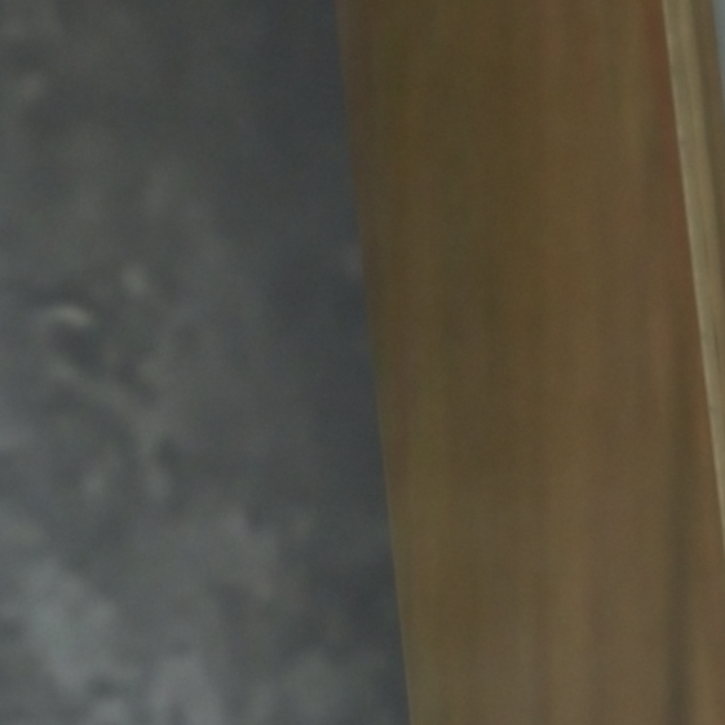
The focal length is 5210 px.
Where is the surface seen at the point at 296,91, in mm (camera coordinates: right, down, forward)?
(-15, -62, 1183)

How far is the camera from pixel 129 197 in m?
1.179

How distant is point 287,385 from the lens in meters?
1.176

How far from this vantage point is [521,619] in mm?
776

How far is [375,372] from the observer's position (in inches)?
42.48

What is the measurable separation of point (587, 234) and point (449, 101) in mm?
192

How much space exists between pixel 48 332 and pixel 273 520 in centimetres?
6.6

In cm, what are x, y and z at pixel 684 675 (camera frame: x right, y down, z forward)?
(3.5, 3.4, 56.9)

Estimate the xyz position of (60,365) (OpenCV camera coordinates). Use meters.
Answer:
(-0.068, 0.001, 1.174)

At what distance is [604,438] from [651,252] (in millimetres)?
73

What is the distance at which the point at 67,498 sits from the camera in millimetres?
1171

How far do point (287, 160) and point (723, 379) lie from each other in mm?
674

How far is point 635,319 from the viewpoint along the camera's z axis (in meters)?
0.583

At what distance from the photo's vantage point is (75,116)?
1.180 m

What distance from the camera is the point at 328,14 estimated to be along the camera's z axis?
118.6cm

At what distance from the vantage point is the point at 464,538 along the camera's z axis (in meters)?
0.875

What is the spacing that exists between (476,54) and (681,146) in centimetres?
23.8
